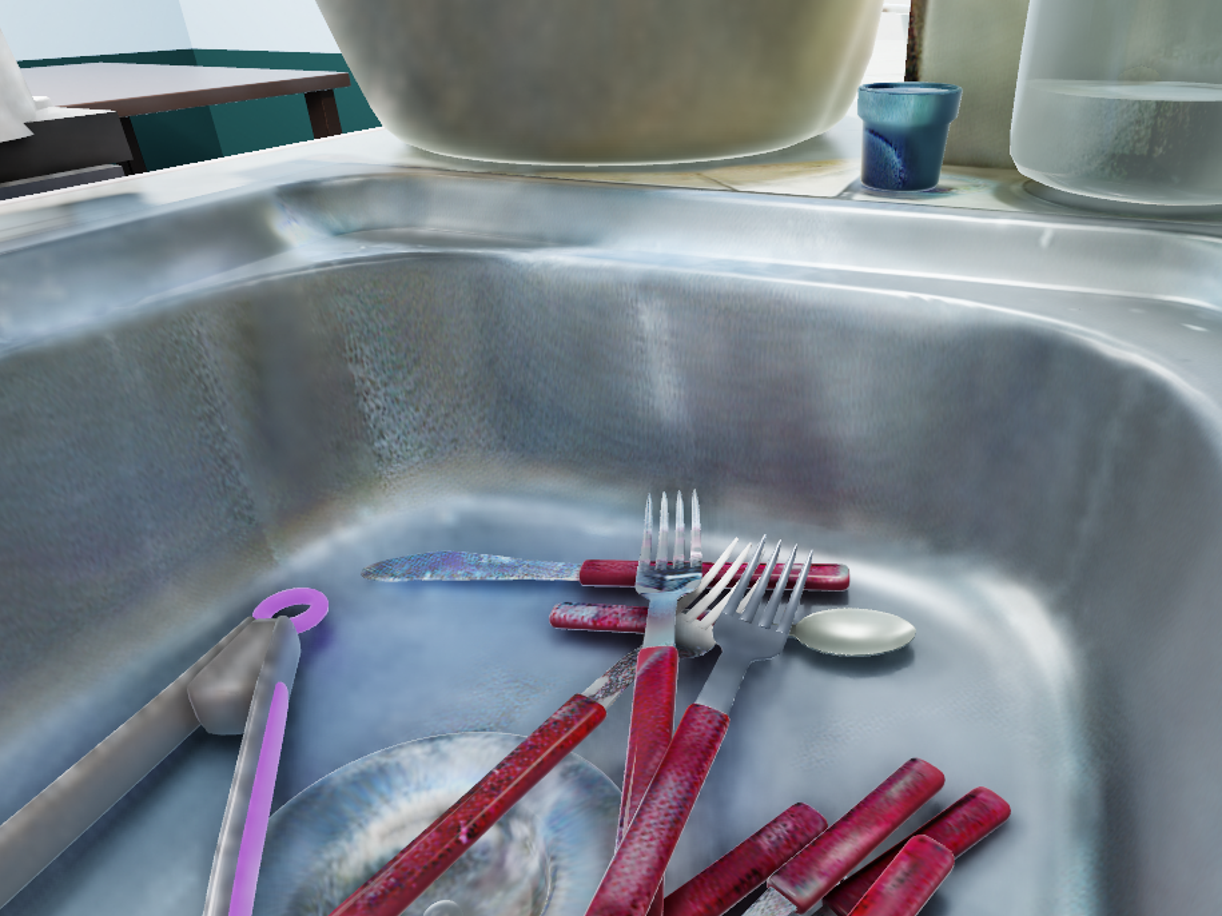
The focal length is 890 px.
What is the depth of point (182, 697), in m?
0.268
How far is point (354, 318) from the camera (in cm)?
35.6
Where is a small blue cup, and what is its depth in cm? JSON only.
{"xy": [904, 144], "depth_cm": 36.0}
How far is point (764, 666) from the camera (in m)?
0.309
